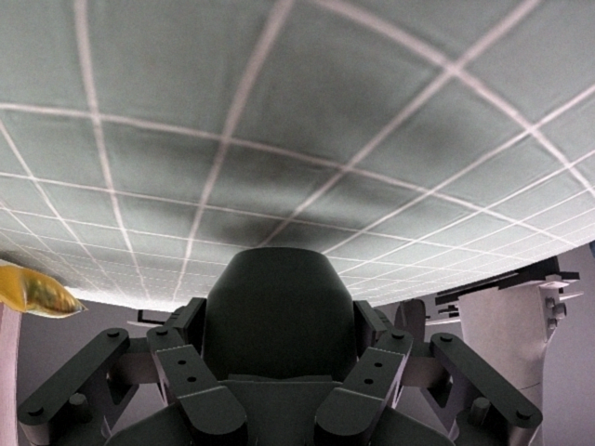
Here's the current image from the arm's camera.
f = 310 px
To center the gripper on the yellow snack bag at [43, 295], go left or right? left
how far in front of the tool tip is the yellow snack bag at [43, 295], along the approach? 0.134 m
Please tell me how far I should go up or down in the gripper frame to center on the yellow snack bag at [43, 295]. 0.056 m down
